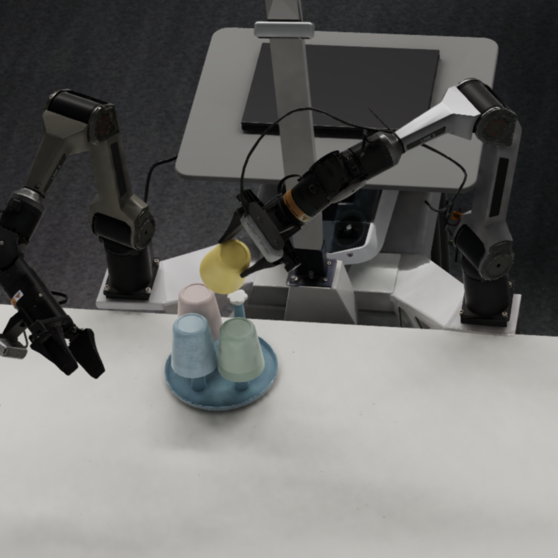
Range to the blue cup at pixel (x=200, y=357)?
approximately 4.36 metres
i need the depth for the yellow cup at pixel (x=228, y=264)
approximately 4.29 metres
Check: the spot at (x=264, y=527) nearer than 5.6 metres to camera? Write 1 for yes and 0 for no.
1
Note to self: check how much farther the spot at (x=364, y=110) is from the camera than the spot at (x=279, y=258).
approximately 0.65 metres
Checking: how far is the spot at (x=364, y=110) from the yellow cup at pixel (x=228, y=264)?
approximately 0.64 metres
